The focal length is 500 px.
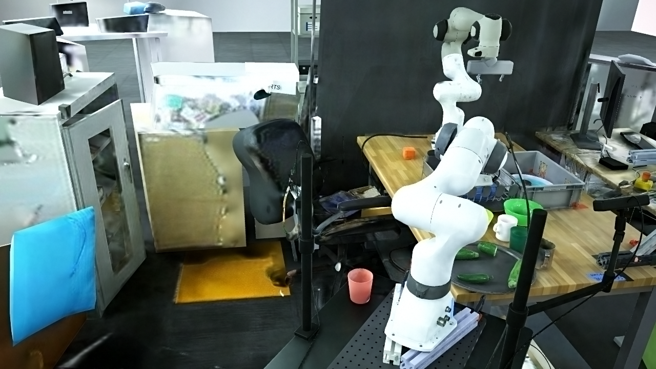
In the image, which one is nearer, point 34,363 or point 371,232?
point 34,363

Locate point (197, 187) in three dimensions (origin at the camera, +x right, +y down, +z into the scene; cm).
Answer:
(-78.8, 2.0, 304.9)

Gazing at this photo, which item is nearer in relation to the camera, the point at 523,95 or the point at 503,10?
the point at 503,10

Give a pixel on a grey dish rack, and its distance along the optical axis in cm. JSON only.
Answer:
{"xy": [504, 177], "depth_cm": 228.3}

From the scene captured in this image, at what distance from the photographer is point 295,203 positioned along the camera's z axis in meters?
1.518

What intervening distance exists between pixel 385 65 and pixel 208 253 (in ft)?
5.226

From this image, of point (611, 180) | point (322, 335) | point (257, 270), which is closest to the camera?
point (322, 335)

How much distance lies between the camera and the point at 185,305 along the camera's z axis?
273.9cm

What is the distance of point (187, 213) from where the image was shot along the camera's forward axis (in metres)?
3.113

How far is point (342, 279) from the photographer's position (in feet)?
9.805

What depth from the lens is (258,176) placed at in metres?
2.710

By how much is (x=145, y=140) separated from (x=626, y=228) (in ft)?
8.015

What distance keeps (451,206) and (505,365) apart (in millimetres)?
386

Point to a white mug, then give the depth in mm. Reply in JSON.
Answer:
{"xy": [504, 232], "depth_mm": 1950}

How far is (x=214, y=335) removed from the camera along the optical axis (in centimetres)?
253.4

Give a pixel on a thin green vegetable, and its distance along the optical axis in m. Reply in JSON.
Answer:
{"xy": [479, 279], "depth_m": 1.702}

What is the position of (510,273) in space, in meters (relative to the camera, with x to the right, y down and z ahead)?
(0.621, 0.304, 1.715)

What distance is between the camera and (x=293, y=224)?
3.373 metres

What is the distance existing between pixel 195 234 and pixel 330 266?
916mm

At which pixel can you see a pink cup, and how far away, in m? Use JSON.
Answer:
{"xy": [363, 281], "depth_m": 1.640}

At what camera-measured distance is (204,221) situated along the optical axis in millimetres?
3152
